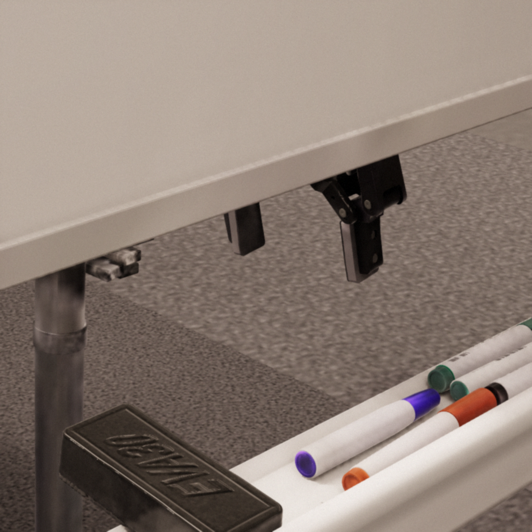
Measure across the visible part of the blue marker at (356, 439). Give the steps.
Physical span ≈ 1.8 cm
Edge pixels: (348, 424), (362, 451)
Span in the image = √((362 - 348)² + (451 - 424)²) = 30 px
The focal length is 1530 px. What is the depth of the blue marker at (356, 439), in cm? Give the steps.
Distance = focal length · physical span / span in the image = 1530 · 1.8 / 30 = 91.8 cm
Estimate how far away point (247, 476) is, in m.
0.86
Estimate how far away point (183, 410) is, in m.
2.53
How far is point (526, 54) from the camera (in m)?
0.80
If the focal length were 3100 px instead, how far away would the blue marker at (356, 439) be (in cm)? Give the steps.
Distance = focal length · physical span / span in the image = 3100 · 1.8 / 30 = 186.0 cm
